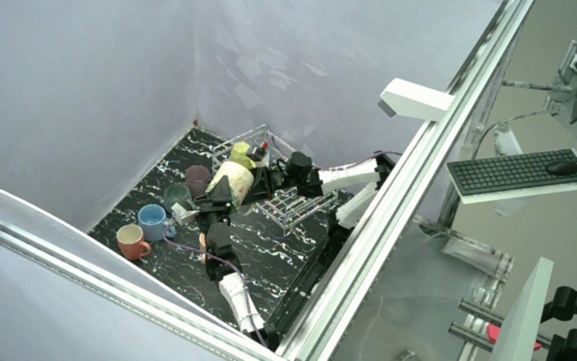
How far from the white wire dish rack at (x=289, y=226) is the computer keyboard at (x=523, y=173)? Roughly 0.77 m in a straight line.
depth from camera for the white wire dish rack at (x=289, y=226) Roughly 2.25 m from the viewpoint.
does the computer keyboard at (x=523, y=173) exceed 1 m in distance from the camera yes
Work out how far the surface at (x=372, y=170) is from the camera's viewpoint. Approximately 1.97 m.
How much further away from here is the surface at (x=481, y=56) than the surface at (x=193, y=318)? by 0.42 m
Give an estimate of the distance between the surface at (x=481, y=56) and the surface at (x=324, y=189). Around 0.74 m, point to point.
Could you estimate how far the surface at (x=324, y=189) is from the camera? The depth is 2.01 m.
What's the camera's distance to the surface at (x=543, y=160)? Roughly 2.05 m.
